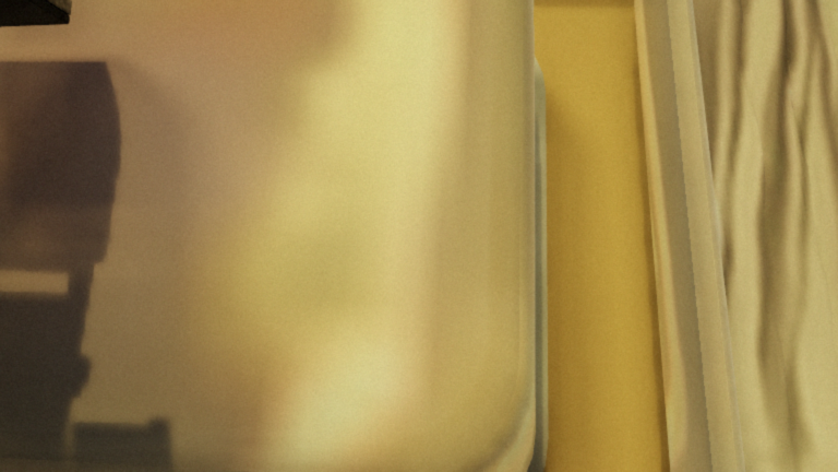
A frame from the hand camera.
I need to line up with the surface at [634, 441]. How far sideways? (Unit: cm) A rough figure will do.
Right by 13 centimetres
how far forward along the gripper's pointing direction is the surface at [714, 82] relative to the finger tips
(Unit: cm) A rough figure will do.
About 5 centimetres
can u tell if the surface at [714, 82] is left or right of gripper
Right
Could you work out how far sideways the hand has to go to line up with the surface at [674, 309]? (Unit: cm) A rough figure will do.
Right by 14 centimetres
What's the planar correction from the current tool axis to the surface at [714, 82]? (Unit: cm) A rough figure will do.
Right by 16 centimetres, up by 5 centimetres
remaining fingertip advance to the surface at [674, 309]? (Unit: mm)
About 23 millimetres
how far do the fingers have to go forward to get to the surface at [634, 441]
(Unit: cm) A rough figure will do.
About 4 centimetres
